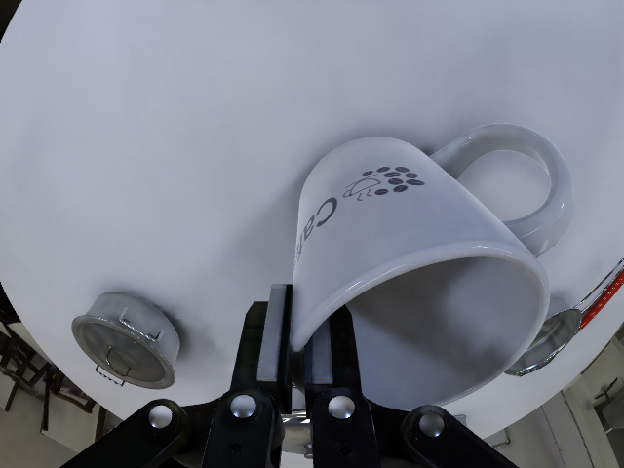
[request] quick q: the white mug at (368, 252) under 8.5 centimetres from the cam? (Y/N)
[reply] Y.
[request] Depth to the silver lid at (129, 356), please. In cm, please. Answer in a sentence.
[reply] It's 18.6 centimetres away.
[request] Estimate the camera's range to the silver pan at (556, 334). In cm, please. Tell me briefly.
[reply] Around 22.7 centimetres.
